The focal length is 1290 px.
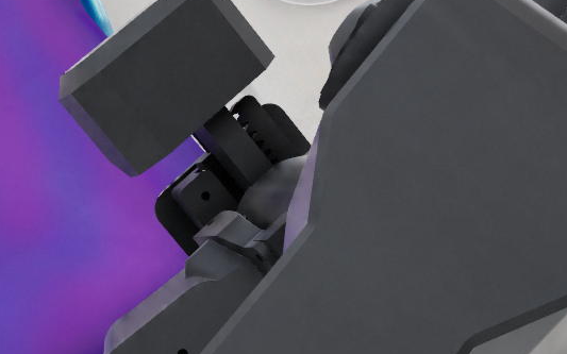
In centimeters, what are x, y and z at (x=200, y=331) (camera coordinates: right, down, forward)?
(-2.4, 4.5, 38.0)

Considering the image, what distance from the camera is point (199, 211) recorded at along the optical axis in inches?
16.51

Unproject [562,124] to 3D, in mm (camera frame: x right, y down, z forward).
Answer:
(54, -10, 251)

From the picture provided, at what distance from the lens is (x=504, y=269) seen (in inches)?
9.46

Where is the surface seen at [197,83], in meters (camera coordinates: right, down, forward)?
(-0.027, -0.030, 0.408)

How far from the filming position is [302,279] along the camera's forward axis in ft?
0.780

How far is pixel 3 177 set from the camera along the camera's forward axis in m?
0.543

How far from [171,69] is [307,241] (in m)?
0.176

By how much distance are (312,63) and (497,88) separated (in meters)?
0.431

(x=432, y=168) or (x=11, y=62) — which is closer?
(x=432, y=168)

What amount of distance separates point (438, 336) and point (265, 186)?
0.177m

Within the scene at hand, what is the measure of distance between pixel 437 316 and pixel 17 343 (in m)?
0.321

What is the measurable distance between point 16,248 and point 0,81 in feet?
0.247

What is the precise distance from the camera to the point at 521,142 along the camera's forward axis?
249 mm

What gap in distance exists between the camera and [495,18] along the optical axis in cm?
25.9

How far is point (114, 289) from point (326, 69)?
20.6 cm

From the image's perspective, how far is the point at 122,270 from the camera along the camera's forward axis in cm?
52.5

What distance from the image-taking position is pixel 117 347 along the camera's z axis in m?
0.378

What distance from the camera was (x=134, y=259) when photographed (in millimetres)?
524
